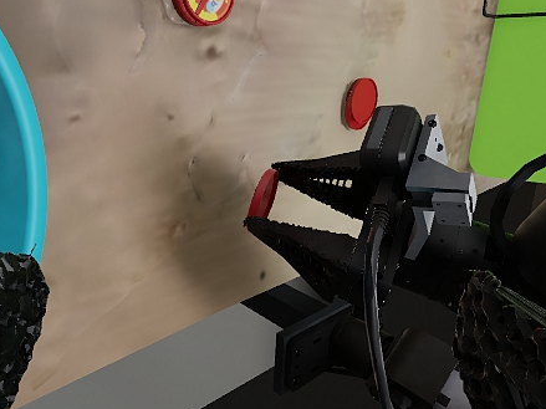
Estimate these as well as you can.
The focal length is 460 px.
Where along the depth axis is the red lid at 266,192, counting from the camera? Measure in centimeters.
34.4 centimeters
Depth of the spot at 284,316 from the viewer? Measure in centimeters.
64.9 centimeters
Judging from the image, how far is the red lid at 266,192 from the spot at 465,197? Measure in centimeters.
15.9 centimeters
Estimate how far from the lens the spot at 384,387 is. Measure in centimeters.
25.2 centimeters
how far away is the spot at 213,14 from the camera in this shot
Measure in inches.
13.6 inches
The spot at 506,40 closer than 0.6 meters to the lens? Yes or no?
No
